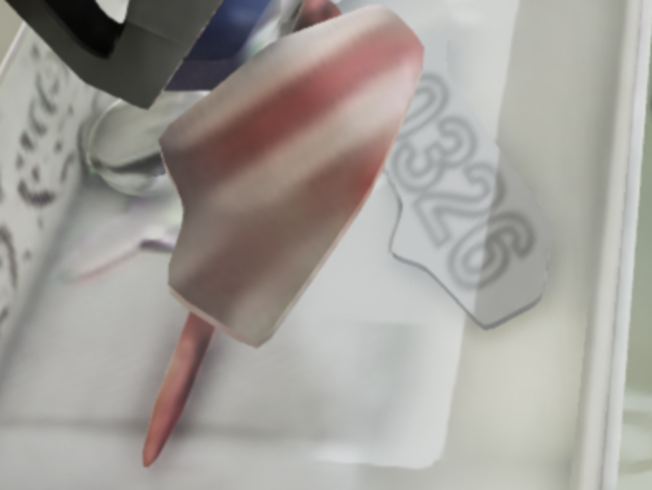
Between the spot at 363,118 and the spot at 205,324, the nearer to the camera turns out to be the spot at 363,118.
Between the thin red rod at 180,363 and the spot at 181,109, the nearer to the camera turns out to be the thin red rod at 180,363.
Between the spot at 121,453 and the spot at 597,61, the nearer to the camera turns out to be the spot at 121,453.
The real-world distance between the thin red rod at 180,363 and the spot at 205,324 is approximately 1.2 cm.
